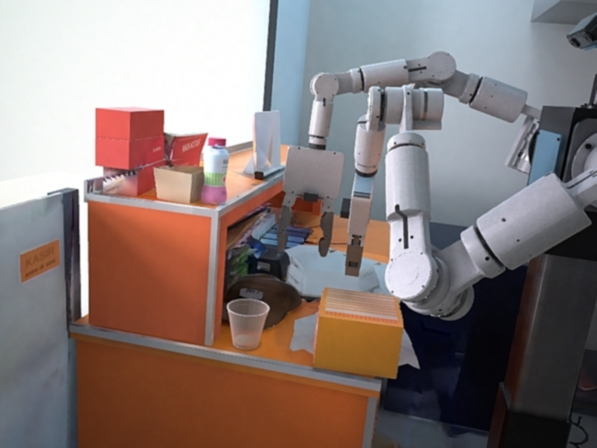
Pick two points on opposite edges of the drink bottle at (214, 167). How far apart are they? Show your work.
Real span ≈ 12.2 cm
Opposite edges: (213, 204), (216, 147)
Span in pixels = √((216 − 213)² + (204 − 147)²) = 57 px
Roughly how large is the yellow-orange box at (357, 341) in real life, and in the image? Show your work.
Real span ≈ 17.2 cm
Opposite edges: (316, 336), (400, 347)
Span in pixels = √((400 − 316)² + (347 − 336)²) = 85 px
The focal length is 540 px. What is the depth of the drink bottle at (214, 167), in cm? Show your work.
Distance = focal length × real span ÷ span in pixels = 540 × 12.2 ÷ 57 = 115.6 cm
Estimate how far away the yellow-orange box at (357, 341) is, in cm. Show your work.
Distance = focal length × real span ÷ span in pixels = 540 × 17.2 ÷ 85 = 109.3 cm
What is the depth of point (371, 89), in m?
0.95
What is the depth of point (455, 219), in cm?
317.9
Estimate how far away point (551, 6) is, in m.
2.37
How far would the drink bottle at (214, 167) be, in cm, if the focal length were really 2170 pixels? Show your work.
Distance = focal length × real span ÷ span in pixels = 2170 × 12.2 ÷ 57 = 464.5 cm
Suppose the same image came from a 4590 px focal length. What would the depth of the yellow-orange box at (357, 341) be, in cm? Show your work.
Distance = focal length × real span ÷ span in pixels = 4590 × 17.2 ÷ 85 = 928.8 cm
